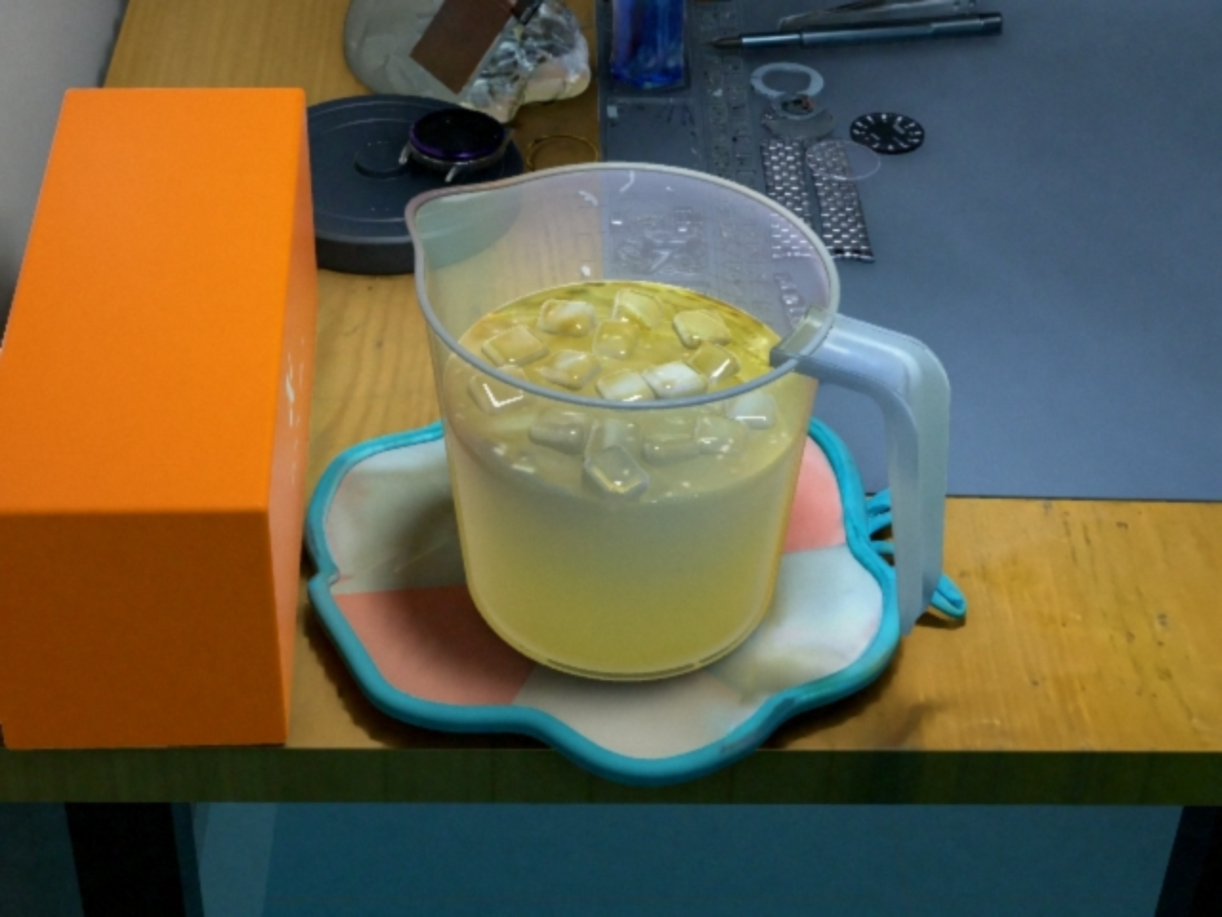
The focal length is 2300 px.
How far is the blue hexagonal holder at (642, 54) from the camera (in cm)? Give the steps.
True span ≈ 3.1 cm
Edges: (613, 42), (683, 45)
Span in the image = √((683 − 613)² + (45 − 42)²) = 70 px
Distance = focal length × true span ÷ span in the image = 2300 × 3.1 ÷ 70 = 101.9 cm
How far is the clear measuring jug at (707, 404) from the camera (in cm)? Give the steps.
True span ≈ 14.7 cm
Edges: (446, 450), (941, 364)
Span in the image = √((941 − 446)² + (450 − 364)²) = 502 px
Distance = focal length × true span ÷ span in the image = 2300 × 14.7 ÷ 502 = 67.4 cm
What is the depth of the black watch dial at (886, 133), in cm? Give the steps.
True span ≈ 3.2 cm
Edges: (850, 133), (923, 133)
Span in the image = 923 − 850 = 73 px
Distance = focal length × true span ÷ span in the image = 2300 × 3.2 ÷ 73 = 100.8 cm
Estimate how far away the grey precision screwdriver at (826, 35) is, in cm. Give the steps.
True span ≈ 14.0 cm
Edges: (700, 45), (1002, 23)
Span in the image = √((1002 − 700)² + (45 − 23)²) = 303 px
Distance = focal length × true span ÷ span in the image = 2300 × 14.0 ÷ 303 = 106.3 cm
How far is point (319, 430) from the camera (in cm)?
82.3
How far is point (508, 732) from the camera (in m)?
0.709
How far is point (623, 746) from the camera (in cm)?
68.9
